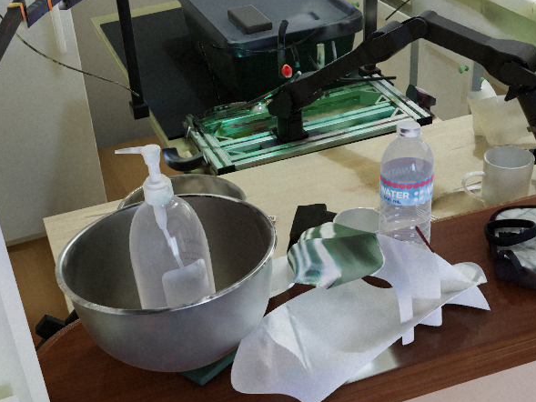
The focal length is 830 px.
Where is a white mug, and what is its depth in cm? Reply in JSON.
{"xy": [501, 185], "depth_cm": 141.8}
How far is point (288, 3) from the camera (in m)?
2.131
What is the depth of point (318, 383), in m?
0.913
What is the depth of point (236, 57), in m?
1.954
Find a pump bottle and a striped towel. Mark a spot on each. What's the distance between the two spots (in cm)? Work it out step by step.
Pump bottle: pixel (186, 257), depth ≈ 89.7 cm
Striped towel: pixel (291, 348), depth ≈ 93.4 cm
Offset across the image ≈ 15.6 cm
Depth offset = 93.4 − 89.7 = 3.7 cm
Straight-line distance = √(offset across the image² + depth offset²) = √(15.6² + 3.7²) = 16.0 cm
